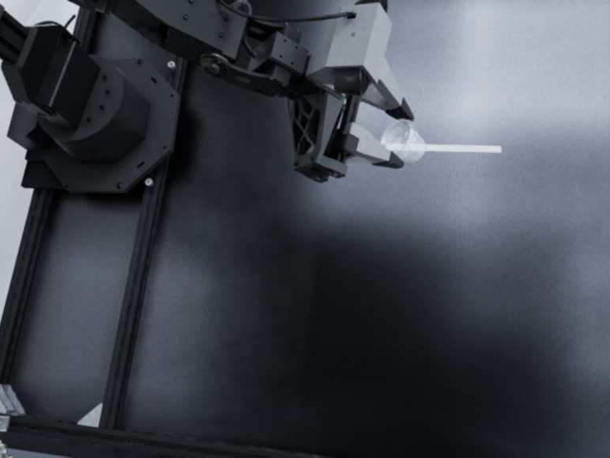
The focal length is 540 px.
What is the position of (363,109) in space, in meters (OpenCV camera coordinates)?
(0.082, -0.168, 0.759)

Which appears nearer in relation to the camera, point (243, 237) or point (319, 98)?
point (319, 98)

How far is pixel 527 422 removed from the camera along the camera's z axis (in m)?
0.62

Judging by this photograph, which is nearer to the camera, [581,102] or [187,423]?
[187,423]

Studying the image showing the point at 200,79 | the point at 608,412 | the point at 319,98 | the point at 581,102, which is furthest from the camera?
the point at 200,79

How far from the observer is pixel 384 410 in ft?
2.12

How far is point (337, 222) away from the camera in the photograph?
0.72m

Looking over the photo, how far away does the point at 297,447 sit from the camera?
2.119 feet

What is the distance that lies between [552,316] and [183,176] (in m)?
0.52

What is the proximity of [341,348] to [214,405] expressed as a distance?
174 millimetres

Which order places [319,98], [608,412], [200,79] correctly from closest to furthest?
1. [319,98]
2. [608,412]
3. [200,79]

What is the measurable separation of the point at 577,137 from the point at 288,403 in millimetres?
502

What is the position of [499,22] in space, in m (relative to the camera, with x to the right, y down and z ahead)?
(0.275, -0.292, 0.769)

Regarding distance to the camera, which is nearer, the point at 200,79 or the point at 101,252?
the point at 101,252

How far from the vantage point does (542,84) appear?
28.94 inches

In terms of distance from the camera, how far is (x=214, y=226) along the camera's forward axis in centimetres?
73.8

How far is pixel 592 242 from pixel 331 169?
37.4cm

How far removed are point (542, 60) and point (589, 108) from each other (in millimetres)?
93

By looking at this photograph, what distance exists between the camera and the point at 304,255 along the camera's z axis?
711mm

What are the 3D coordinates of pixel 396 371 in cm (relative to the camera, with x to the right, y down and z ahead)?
(11.1, 17.3, 65.6)

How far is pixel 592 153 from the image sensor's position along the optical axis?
70.0cm

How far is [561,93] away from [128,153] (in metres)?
0.59

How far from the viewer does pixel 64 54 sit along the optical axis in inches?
25.16
